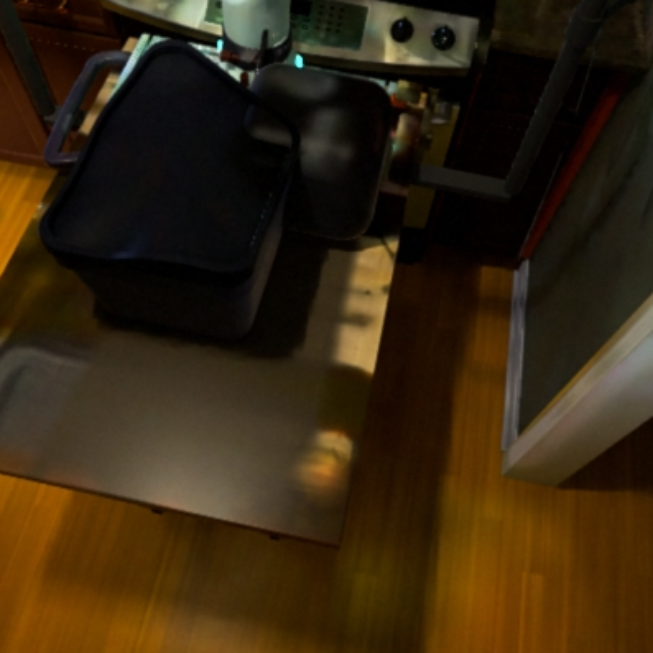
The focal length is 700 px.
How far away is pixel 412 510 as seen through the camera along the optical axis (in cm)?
181.4

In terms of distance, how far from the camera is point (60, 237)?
0.902 metres

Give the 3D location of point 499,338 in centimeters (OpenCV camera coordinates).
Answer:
(50.0, 3.0, 202.4)

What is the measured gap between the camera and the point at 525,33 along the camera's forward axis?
1.285 meters

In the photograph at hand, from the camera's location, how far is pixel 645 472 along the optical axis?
1.875m

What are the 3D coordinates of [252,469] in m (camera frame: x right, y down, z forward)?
(-0.102, 0.198, 1.016)

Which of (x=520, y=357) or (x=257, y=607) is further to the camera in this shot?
(x=520, y=357)

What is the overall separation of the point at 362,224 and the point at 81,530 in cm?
112.6

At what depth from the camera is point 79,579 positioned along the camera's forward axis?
1.724 metres

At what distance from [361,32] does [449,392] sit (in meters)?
1.023

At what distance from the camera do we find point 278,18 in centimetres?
108.9

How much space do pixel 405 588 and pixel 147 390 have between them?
97.0 cm

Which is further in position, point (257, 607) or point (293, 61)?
point (257, 607)

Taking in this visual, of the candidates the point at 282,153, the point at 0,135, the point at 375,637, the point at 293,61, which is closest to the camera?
the point at 282,153

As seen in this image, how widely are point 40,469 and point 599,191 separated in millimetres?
1190

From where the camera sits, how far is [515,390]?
1.889 meters

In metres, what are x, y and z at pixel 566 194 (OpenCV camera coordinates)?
(0.613, -0.336, 1.744)

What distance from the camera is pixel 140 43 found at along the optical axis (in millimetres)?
1318

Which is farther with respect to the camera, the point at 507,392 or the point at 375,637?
the point at 507,392

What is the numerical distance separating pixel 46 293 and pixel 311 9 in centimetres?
72.1

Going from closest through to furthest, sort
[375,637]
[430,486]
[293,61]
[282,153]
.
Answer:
[282,153] → [293,61] → [375,637] → [430,486]

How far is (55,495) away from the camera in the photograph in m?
1.800

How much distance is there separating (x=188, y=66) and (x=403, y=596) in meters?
1.300
